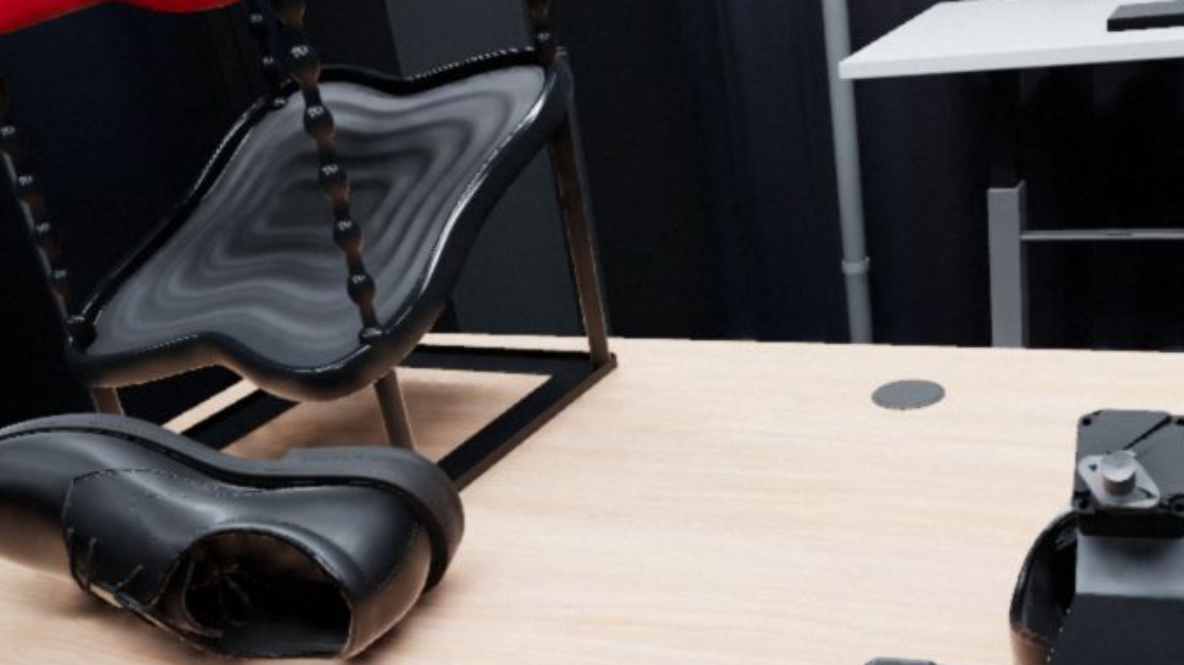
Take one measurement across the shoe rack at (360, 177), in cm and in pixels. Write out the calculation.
True size: about 35.0 cm
Edges: (17, 194), (562, 62)
Size in the image = sqrt((562 - 17)^2 + (194 - 62)^2) = 561 px
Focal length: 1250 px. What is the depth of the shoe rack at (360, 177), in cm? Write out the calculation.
Depth = focal length * true size / size in the image = 1250 * 35.0 / 561 = 78.0 cm
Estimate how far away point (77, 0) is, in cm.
68.0
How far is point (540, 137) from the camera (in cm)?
80.5
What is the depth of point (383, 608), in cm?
59.7
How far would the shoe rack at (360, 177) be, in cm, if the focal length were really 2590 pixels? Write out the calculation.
Depth = focal length * true size / size in the image = 2590 * 35.0 / 561 = 161.6 cm
